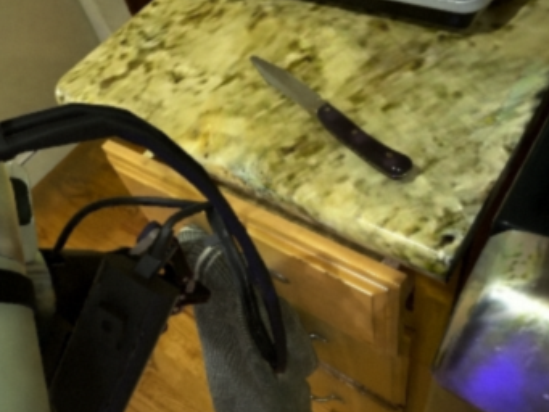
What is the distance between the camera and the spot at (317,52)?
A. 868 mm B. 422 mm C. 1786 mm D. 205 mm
B.
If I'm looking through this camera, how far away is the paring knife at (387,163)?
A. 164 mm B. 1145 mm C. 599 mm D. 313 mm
D.
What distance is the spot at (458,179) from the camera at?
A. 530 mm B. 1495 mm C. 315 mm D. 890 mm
C.
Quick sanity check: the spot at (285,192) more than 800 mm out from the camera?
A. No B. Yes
A.
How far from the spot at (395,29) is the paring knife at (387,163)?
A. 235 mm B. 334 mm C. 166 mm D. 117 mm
C.
